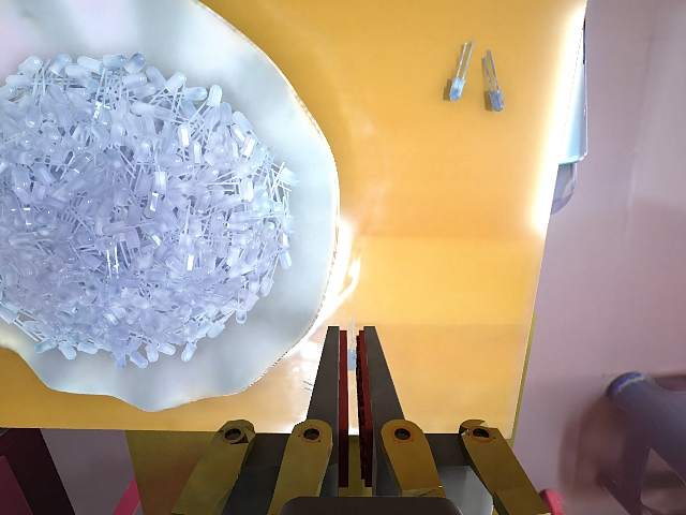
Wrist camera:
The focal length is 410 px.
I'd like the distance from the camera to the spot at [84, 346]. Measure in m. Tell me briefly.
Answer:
Estimated at 0.201 metres.
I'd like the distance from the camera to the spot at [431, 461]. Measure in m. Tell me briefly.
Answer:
Estimated at 0.094 metres.
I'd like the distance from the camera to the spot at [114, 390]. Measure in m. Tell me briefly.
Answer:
Estimated at 0.209 metres.
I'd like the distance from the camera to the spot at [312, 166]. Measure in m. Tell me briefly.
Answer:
Estimated at 0.169 metres.
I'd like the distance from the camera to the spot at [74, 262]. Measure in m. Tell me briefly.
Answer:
Estimated at 0.173 metres.
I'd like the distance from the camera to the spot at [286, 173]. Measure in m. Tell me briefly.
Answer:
Estimated at 0.168 metres.
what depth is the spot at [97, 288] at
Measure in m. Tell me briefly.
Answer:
Approximately 0.179 metres.
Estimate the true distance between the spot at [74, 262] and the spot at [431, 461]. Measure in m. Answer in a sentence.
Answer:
I'd say 0.163 metres.
